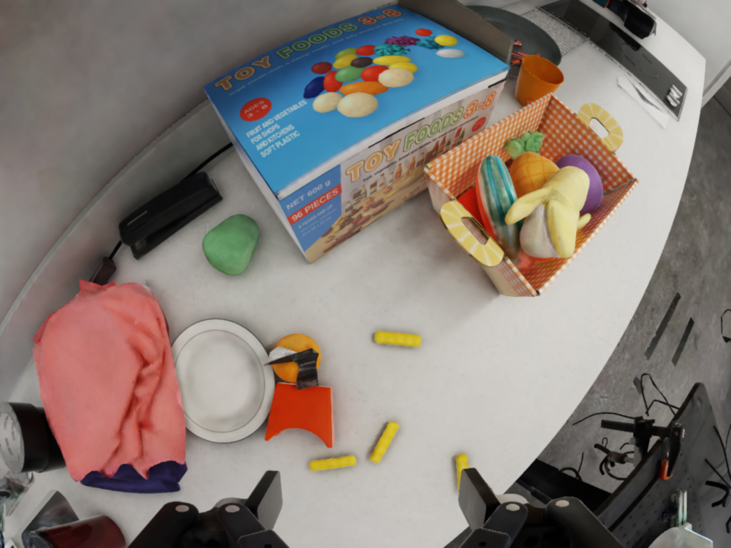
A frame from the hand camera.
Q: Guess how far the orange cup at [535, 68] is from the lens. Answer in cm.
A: The distance from the camera to the orange cup at [535, 68] is 45.5 cm.
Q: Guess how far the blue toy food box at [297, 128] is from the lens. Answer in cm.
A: The distance from the camera to the blue toy food box at [297, 128] is 26.5 cm.
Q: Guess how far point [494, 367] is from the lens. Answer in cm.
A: The distance from the camera to point [494, 367] is 37.1 cm.
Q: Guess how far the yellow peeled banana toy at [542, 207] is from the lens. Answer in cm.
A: The distance from the camera to the yellow peeled banana toy at [542, 207] is 29.0 cm.
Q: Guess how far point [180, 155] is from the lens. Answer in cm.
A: The distance from the camera to point [180, 155] is 40.0 cm.
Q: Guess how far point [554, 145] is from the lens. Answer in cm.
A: The distance from the camera to point [554, 145] is 42.0 cm.
